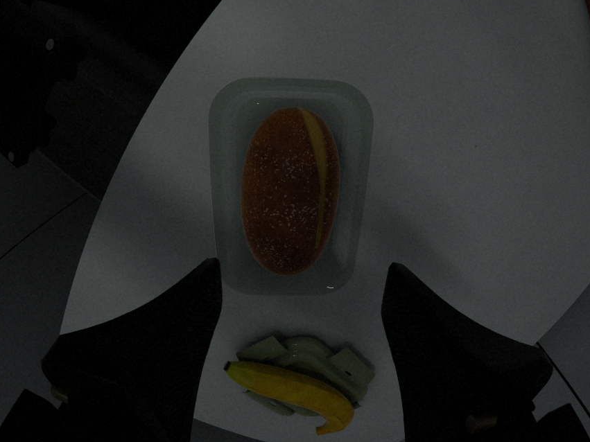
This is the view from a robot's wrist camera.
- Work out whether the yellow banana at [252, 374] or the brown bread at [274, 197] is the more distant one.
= yellow banana
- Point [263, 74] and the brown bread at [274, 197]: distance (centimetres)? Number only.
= 8.9
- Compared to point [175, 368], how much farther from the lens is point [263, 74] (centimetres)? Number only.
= 12.1
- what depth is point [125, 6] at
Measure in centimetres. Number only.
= 52.1
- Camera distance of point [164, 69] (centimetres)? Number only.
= 81.7
